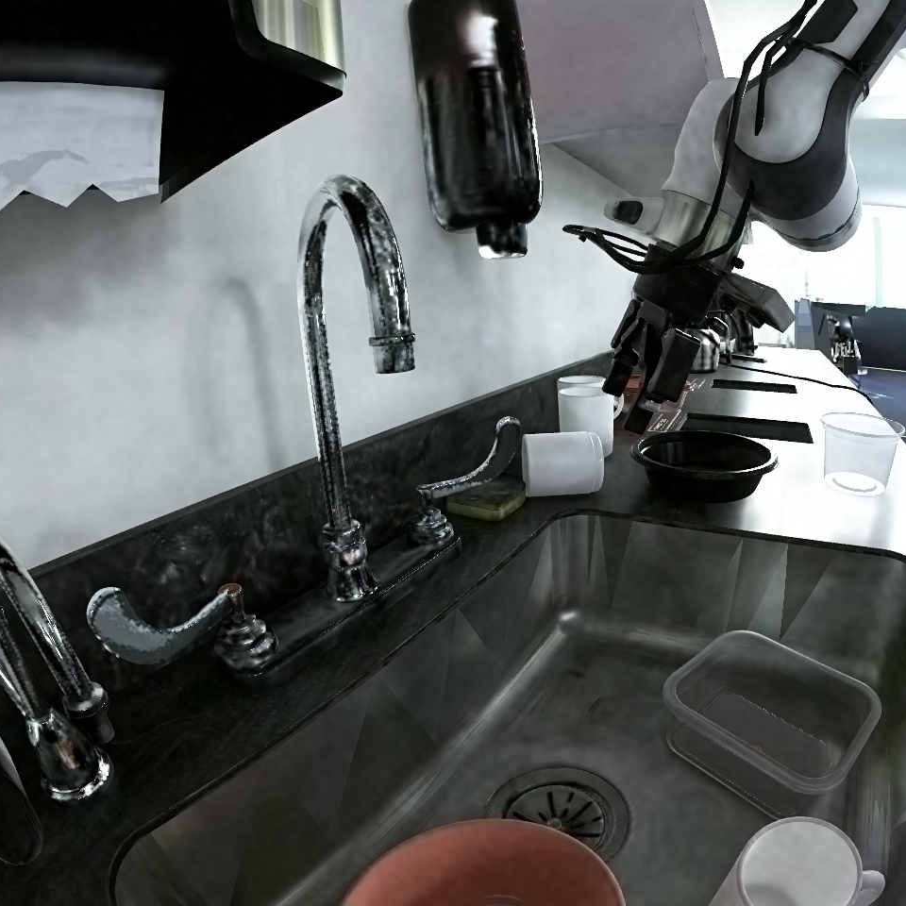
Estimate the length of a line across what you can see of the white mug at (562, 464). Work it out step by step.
Real size: about 6.9 cm
Endpoints: (561, 432), (564, 494)
Size in the image = sqrt((564 - 561)^2 + (494 - 432)^2) = 62 px
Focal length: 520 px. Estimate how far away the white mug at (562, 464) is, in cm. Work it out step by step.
Distance from the camera = focal length * real size / size in the image = 520 * 6.9 / 62 = 57.9 cm
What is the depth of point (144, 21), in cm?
12.3
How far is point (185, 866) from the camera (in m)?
0.203
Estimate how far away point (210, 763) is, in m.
0.235
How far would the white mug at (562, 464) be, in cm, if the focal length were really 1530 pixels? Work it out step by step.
Distance from the camera = focal length * real size / size in the image = 1530 * 6.9 / 62 = 170.3 cm
